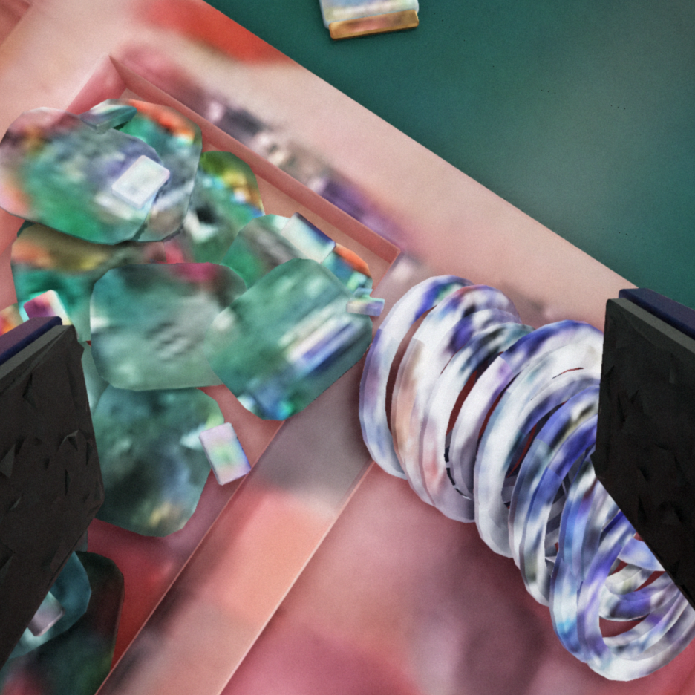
If you stretched a string from the small rectangular block @ 348,0 straight to pixel 688,52, how long would it be? around 10.1 centimeters
How far into the scene is the small rectangular block @ 348,0, counting from the camera? around 20.3 centimeters
Depth of pixel 33,342 from the viewer? around 8.1 centimeters
What's the range from the camera to pixel 370,584? around 16.8 centimeters
